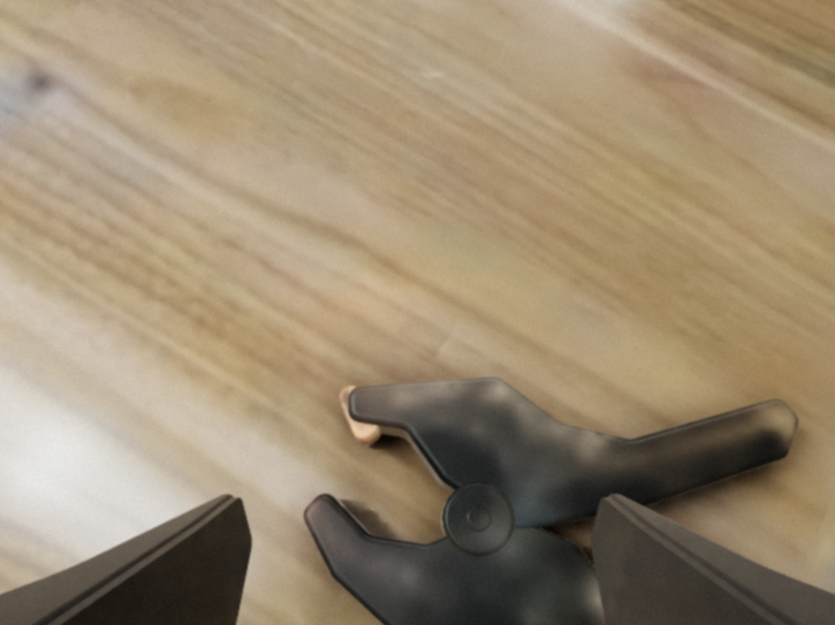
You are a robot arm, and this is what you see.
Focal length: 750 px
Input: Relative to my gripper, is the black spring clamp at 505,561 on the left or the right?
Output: right
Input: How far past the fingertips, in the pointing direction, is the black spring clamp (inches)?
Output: 1.2
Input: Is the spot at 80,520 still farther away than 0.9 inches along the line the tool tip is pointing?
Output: yes
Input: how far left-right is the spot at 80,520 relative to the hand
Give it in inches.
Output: 3.4 left
